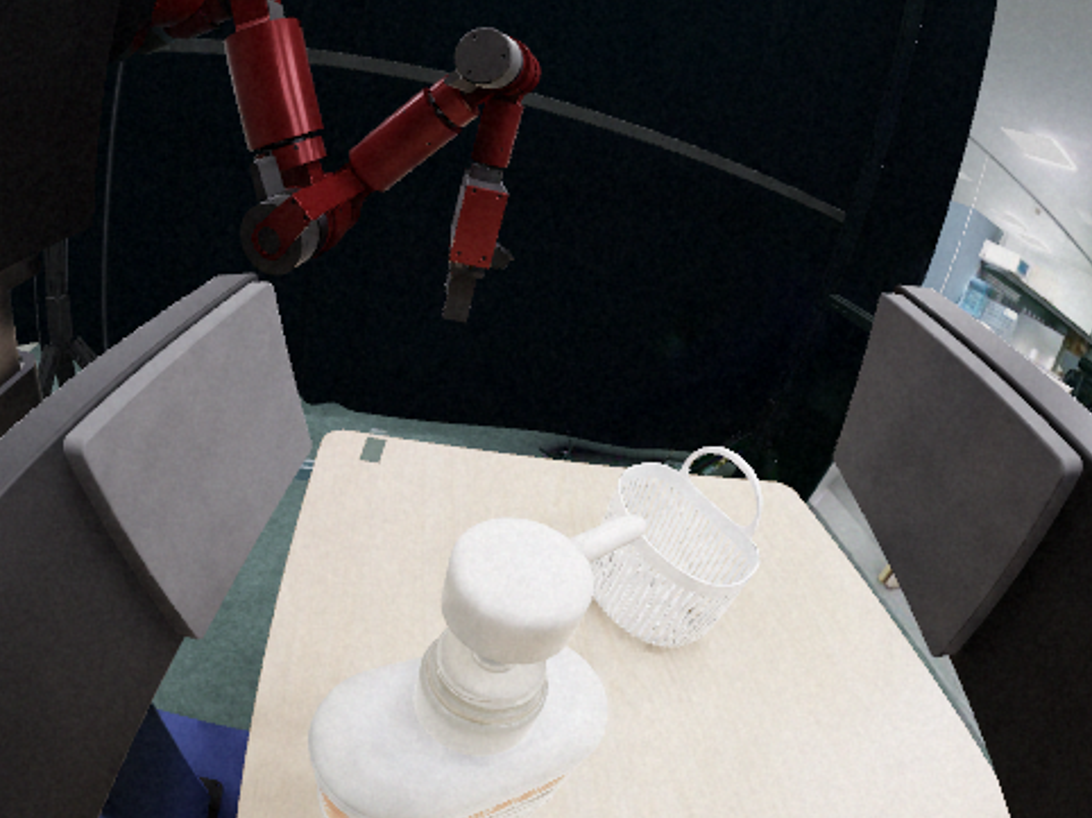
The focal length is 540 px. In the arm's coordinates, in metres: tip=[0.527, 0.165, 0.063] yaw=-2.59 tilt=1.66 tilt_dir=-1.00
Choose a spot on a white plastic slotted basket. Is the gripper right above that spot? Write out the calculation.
White plastic slotted basket: pixel (664, 565)
Where the gripper would land: (441, 763)
Error right in the picture ~ 0.128 m
Error up in the picture ~ 0.204 m
Picture right, in the arm's axes = (cos(yaw), sin(yaw)) = (cos(-2.59), sin(-2.59)) = (-0.852, -0.524)
Picture up, in the arm's axes = (-sin(yaw), cos(yaw)) = (0.524, -0.852)
Move = error right * picture right + error up * picture up = 0.128 * (-0.852, -0.524) + 0.204 * (0.524, -0.852) = (-0.002, -0.241) m
Goal = tip + move = (0.527, 0.165) + (-0.002, -0.241) = (0.525, -0.076) m
Distance to move = sqrt((-0.002)**2 + (-0.241)**2) = 0.241 m
Lined up (within 0.02 m)? 0.241 >= 0.02, so no
